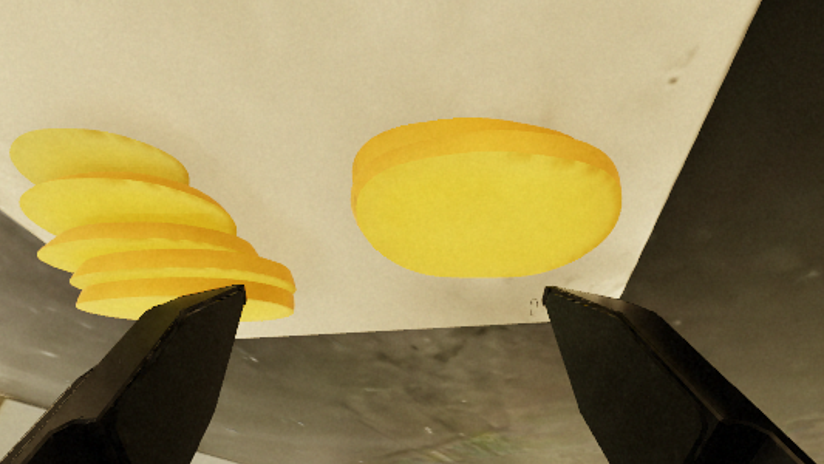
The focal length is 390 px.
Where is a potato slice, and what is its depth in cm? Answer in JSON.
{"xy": [47, 158], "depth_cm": 10.1}
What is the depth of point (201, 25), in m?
0.081
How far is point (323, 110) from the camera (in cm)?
9.5
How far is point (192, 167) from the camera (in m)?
0.111
